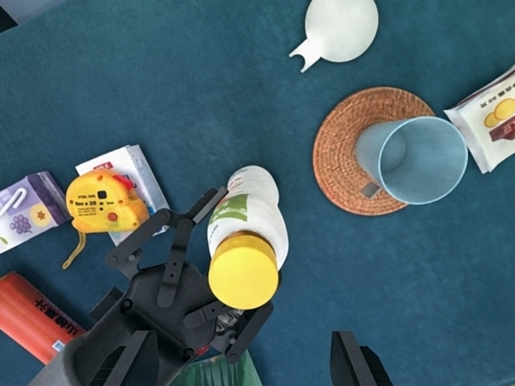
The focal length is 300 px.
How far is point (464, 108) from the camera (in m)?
0.33
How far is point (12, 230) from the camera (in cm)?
35.7
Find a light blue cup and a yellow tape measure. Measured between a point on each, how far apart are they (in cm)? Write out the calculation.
Light blue cup: pixel (418, 153), depth: about 33.5 cm
Yellow tape measure: pixel (104, 207), depth: about 31.2 cm
Gap across the image: about 34.3 cm
Depth gap = 33.5 - 31.2 = 2.3 cm
Distance = sqrt(gap across the image^2 + depth gap^2) = sqrt(34.3^2 + 2.3^2) = 34.4 cm
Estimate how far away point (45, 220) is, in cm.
35.4
